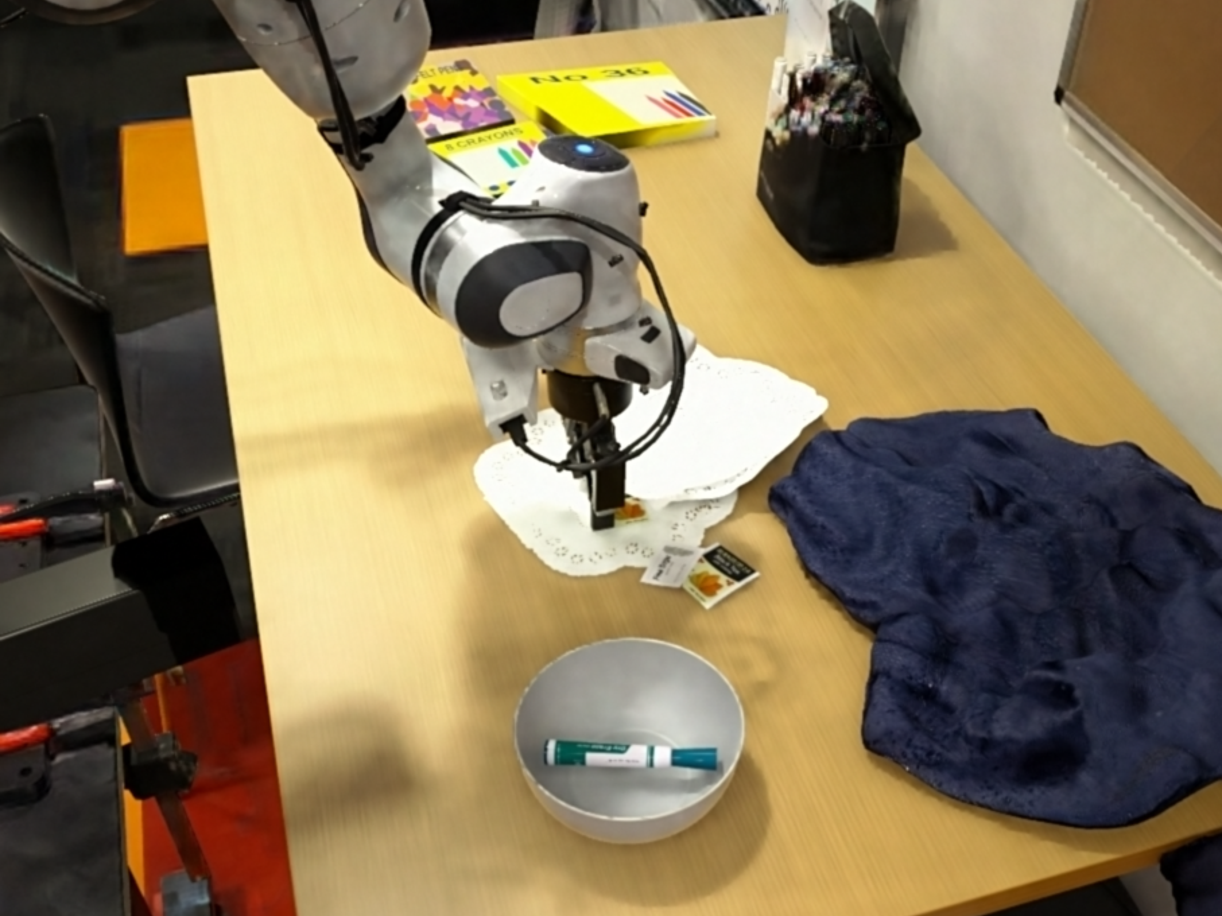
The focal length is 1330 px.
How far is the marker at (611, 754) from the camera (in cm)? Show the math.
Physical size ≈ 9.5 cm
Edges: (544, 751), (670, 757)
Apparent size = √((670 - 544)² + (757 - 751)²) = 126 px
Depth = focal length · physical size / apparent size = 1330 · 9.5 / 126 = 100.3 cm
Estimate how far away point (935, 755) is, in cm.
101.6
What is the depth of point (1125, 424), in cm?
135.8
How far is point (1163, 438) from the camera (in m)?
1.344
